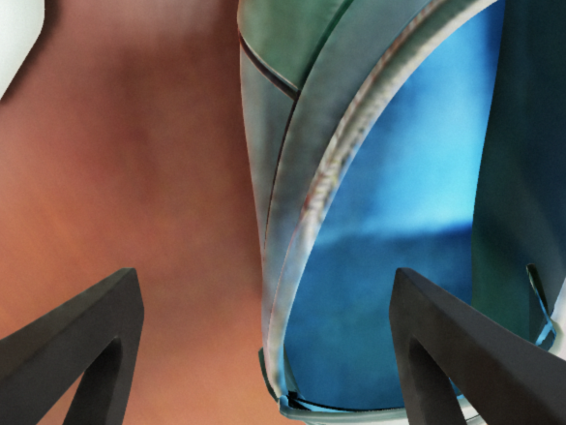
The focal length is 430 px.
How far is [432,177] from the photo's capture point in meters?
0.149

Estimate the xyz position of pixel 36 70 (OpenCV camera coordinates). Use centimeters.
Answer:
(-8.4, -4.8, 14.5)

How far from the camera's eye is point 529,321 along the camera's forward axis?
140 mm

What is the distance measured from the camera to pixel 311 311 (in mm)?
204

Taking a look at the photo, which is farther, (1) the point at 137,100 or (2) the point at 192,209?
(2) the point at 192,209

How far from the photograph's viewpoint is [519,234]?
0.138 metres

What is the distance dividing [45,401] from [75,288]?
0.157 metres

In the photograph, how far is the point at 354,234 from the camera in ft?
0.549

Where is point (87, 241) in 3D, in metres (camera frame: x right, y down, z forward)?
(-0.085, 0.013, 0.187)

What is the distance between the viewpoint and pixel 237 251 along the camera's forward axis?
0.642ft

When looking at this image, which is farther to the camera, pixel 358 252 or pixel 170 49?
pixel 358 252

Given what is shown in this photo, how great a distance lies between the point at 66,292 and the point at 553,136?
7.90 inches

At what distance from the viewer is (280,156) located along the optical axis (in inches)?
2.76

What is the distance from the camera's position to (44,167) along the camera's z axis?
166 mm

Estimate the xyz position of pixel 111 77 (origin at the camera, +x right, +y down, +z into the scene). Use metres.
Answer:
(-0.059, -0.047, 0.149)

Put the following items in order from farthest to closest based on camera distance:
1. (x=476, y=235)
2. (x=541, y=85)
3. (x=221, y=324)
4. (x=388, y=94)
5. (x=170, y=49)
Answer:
(x=221, y=324) → (x=476, y=235) → (x=170, y=49) → (x=541, y=85) → (x=388, y=94)

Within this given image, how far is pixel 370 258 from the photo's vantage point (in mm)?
181

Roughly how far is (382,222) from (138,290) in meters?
0.099

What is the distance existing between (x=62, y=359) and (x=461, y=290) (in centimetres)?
18.2

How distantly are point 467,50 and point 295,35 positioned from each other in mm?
78

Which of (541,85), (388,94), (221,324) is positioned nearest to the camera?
(388,94)

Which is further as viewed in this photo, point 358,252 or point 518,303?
point 358,252

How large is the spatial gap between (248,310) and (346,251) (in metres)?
0.069
